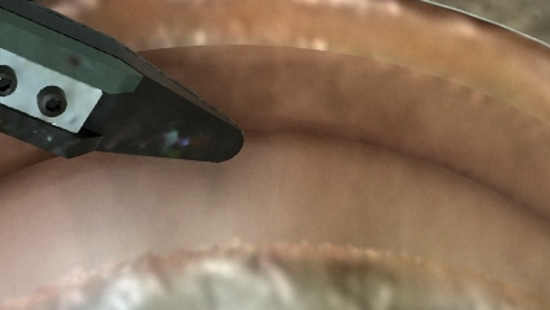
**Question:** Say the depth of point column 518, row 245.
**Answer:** 39.0 centimeters

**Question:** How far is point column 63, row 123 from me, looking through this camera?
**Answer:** 34.4 centimeters

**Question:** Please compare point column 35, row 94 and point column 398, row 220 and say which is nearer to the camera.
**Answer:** point column 35, row 94

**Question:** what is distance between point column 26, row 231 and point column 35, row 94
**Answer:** 5.7 centimeters

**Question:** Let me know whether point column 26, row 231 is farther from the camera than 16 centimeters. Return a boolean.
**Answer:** true

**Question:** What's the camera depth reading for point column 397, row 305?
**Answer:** 38.5 centimeters

